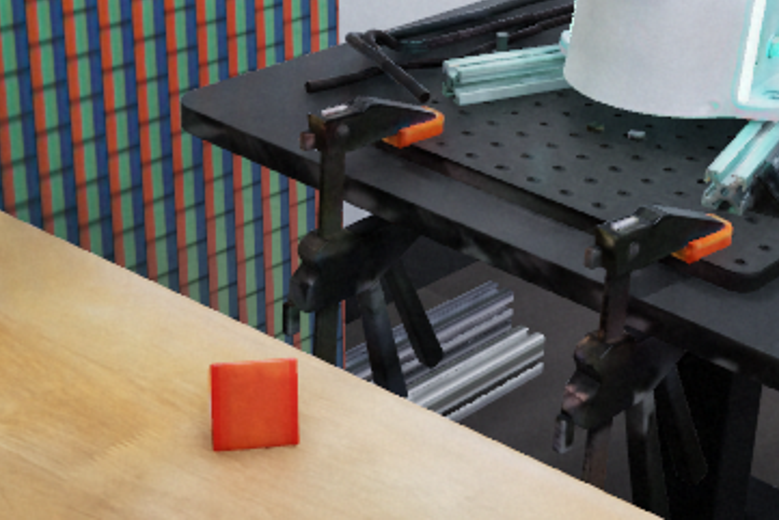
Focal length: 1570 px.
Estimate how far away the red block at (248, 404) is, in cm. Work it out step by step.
True size ~ 3.8 cm
Endpoints: (209, 407), (297, 402)
Size in the image = sqrt((297 - 209)**2 + (407 - 402)**2) = 88 px
Depth = focal length * true size / size in the image = 1570 * 3.8 / 88 = 67.8 cm
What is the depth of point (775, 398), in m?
2.174
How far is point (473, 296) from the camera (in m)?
2.166
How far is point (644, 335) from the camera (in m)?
0.890
